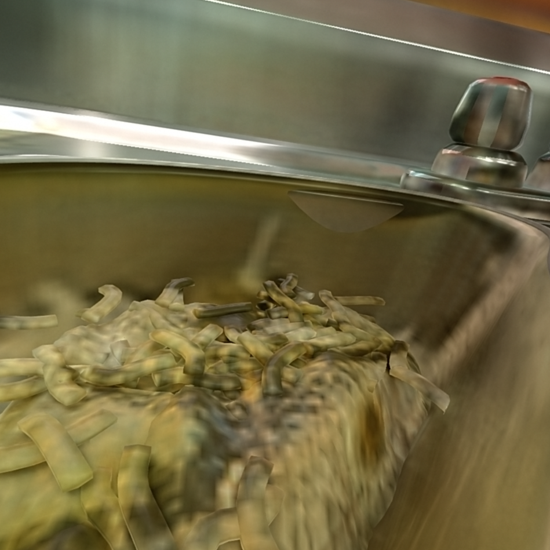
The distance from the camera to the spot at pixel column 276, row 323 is 11.6 centimeters.
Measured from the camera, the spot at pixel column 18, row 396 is 7.8 centimeters away.
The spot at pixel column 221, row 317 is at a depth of 12.0 centimeters.
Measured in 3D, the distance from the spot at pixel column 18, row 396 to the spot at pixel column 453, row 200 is 14.9 centimeters.
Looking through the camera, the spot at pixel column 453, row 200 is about 15.3 centimeters away.
